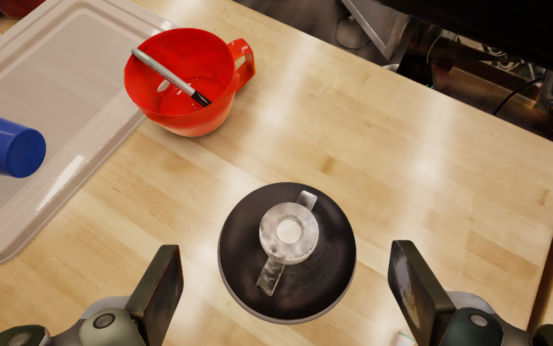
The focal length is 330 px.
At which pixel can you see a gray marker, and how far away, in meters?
(161, 70), 0.415 meters

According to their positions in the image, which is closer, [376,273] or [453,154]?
[376,273]

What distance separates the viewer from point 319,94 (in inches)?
18.89

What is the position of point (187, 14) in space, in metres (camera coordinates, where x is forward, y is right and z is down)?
(0.546, -0.149, -0.265)

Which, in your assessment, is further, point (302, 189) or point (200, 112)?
point (200, 112)

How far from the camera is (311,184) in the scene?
42.4cm

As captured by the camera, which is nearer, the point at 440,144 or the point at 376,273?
the point at 376,273

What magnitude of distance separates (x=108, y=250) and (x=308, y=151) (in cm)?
27.9

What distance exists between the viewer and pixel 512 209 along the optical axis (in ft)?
1.34

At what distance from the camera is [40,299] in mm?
373

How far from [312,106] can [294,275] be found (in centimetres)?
36.0

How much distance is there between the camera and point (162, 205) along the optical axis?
41.5 centimetres

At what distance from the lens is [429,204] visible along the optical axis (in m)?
0.41

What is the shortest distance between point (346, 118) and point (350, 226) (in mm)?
324

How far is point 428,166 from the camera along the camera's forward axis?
43.2 cm

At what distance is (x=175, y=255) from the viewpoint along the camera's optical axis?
124 millimetres

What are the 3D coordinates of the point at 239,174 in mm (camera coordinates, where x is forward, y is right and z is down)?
(431, -49, 2)

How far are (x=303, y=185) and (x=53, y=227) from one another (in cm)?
37.9
